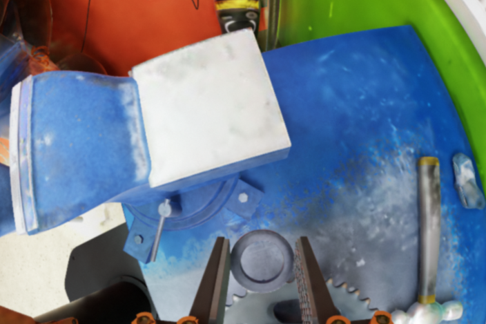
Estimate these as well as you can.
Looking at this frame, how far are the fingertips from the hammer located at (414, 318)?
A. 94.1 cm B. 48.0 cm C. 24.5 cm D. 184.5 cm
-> C.
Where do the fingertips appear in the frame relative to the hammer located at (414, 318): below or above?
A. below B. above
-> B.
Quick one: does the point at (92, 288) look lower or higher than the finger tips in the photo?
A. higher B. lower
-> B.
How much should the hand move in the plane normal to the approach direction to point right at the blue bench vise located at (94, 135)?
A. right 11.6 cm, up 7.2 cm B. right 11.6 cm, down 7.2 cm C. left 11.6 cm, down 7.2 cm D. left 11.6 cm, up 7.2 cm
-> D.
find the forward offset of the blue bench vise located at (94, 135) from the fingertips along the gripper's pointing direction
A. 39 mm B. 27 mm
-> B.
